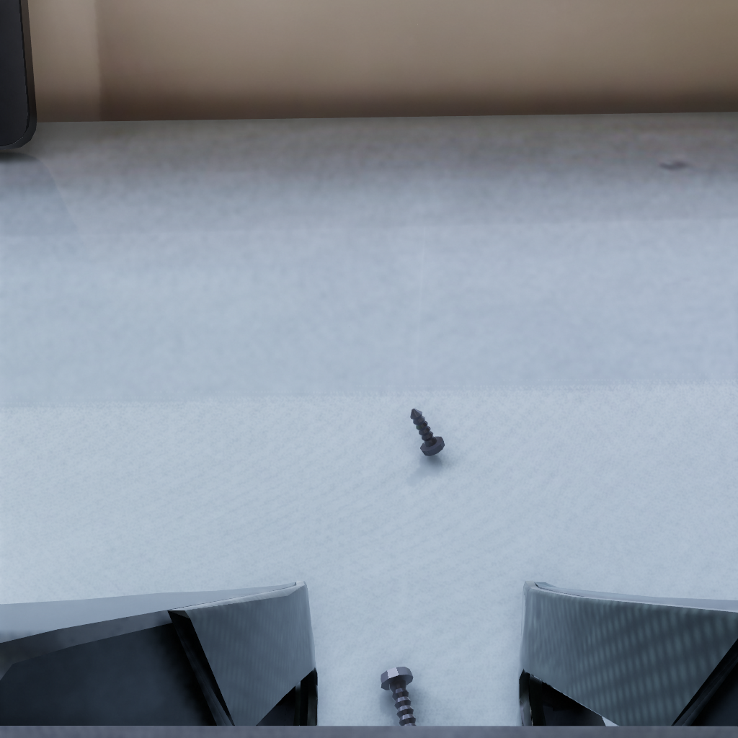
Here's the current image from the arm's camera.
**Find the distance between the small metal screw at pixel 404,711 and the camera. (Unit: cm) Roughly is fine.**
11

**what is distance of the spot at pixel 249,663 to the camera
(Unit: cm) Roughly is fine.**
6

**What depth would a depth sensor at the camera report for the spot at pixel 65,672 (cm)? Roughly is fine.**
3

